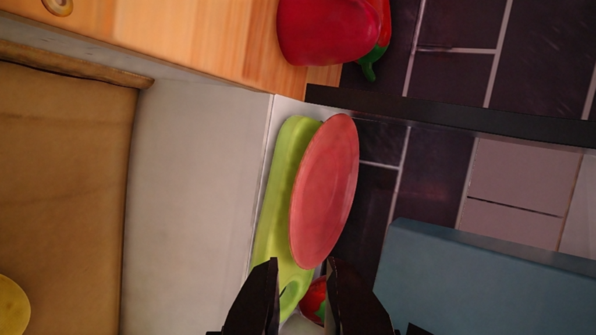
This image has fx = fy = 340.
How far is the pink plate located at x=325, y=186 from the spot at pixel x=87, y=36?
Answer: It comes to 0.156 m.
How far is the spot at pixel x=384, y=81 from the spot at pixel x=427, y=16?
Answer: It comes to 0.046 m.
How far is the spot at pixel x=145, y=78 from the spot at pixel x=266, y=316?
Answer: It comes to 0.164 m.
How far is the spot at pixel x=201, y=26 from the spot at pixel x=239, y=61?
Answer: It comes to 0.025 m.
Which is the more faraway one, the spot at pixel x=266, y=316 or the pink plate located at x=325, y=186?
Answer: Probably the pink plate located at x=325, y=186.
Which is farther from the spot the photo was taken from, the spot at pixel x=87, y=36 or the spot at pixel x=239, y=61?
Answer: Looks like the spot at pixel x=239, y=61.
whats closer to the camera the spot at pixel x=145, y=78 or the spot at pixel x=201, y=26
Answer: The spot at pixel x=201, y=26 is nearer.
